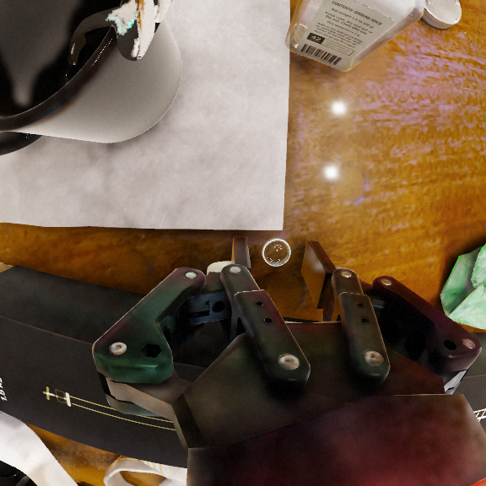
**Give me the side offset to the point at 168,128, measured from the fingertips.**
60 millimeters to the left.

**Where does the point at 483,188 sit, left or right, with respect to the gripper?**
Right.

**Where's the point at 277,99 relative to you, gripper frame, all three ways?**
1 millimeter to the right, 85 millimeters up, 20 millimeters forward.

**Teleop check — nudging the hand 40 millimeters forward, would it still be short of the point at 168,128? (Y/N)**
N.

